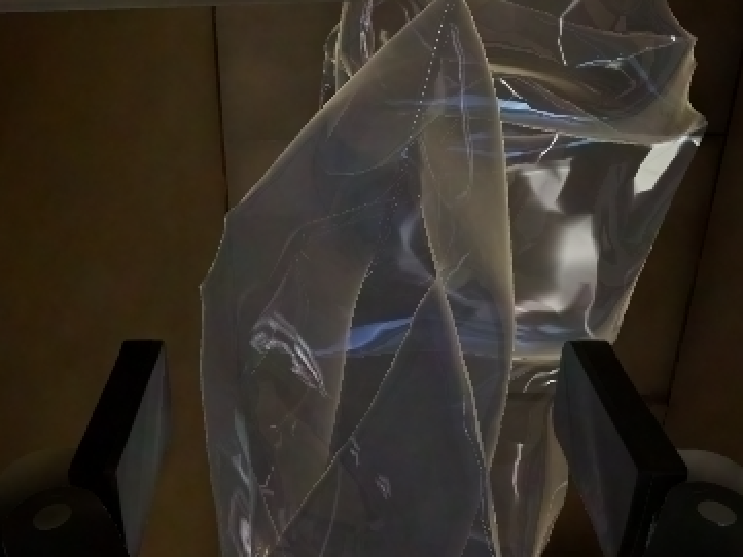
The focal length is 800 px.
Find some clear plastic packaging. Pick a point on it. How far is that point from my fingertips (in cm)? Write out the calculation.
Where the fingertips would meet: at (362, 348), depth ≈ 15.8 cm
Clear plastic packaging: at (338, 346), depth ≈ 13.0 cm
Ahead = object depth - fingertip depth = 13.0 - 15.8 = -2.8 cm
Right of the fingertips ≈ -0.5 cm
Down from the fingertips ≈ -0.4 cm
Distance = √(ahead² + right² + down²) = √((-2.8)² + (-0.5)² + (-0.4)²) = 2.9 cm
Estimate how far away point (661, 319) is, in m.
0.353
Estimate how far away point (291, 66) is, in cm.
31.5
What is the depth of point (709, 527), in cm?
10.3
